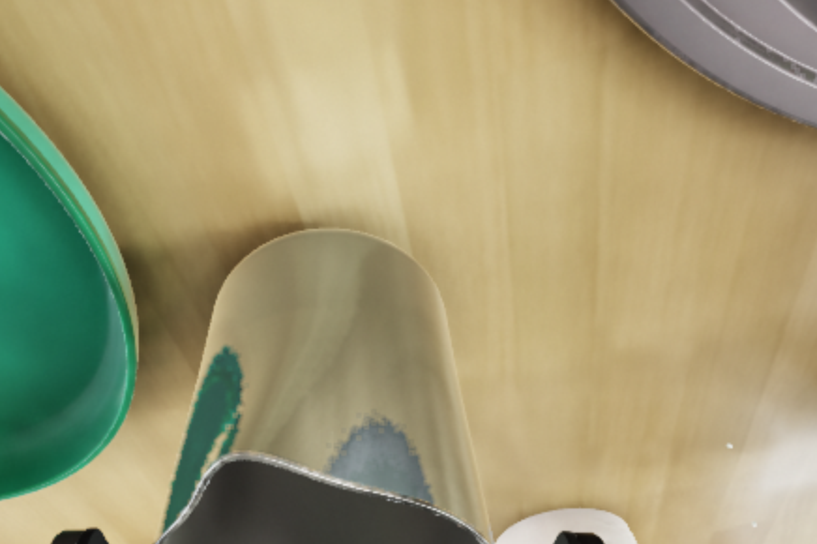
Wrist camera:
How far in front of the tool tip does the silver metal pitcher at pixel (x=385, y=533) sit along the gripper's axis, ignoring sideways offset? (in centimeters) -> 0.8
Sideways, where's the spot at pixel (x=461, y=36) compared to the fingertips? (in centimeters) -> right by 2.9
How far does the arm still need to advance before the fingertips are even with the spot at pixel (x=461, y=36)? (in centimeters) -> 6.7
How far does the silver metal pitcher sit to either side of the jaws? (in centimeters) -> right by 1.4
What distance along the pointing axis separates the jaws from the spot at pixel (x=660, y=244)? (in centimeters) -> 6.7
Compared with the jaws, is the spot at pixel (x=540, y=417) on the left or the right? -> right
Relative to the gripper, how far over to the left or right is the spot at pixel (x=660, y=244)? (in centimeters) -> right by 9.5
